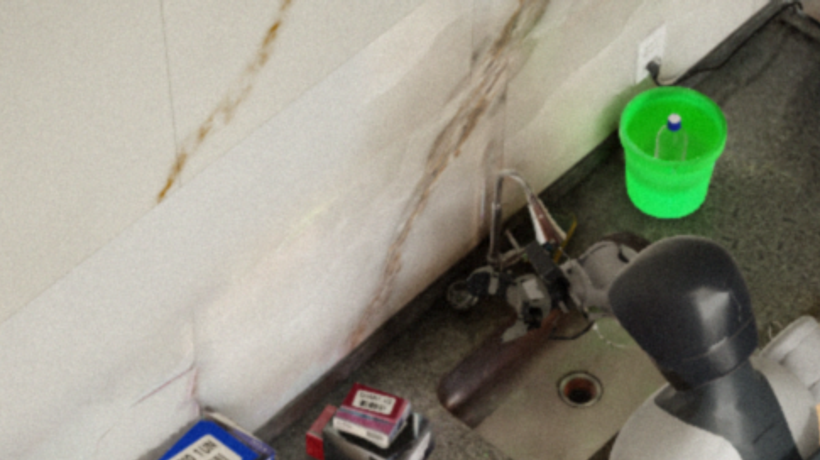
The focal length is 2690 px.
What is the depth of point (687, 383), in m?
3.97
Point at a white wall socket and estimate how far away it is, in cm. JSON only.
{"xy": [651, 41], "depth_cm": 484.5}
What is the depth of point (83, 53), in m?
3.52
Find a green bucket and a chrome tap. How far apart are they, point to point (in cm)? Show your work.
Green bucket: at (699, 112), depth ≈ 489.1 cm
Chrome tap: at (538, 213), depth ≈ 450.6 cm
Difference in the image plane ≈ 36.5 cm
Depth difference = 489.1 - 450.6 = 38.5 cm
Distance = √(difference in the image plane² + depth difference²) = √(36.5² + 38.5²) = 53.1 cm
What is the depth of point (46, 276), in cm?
375.7
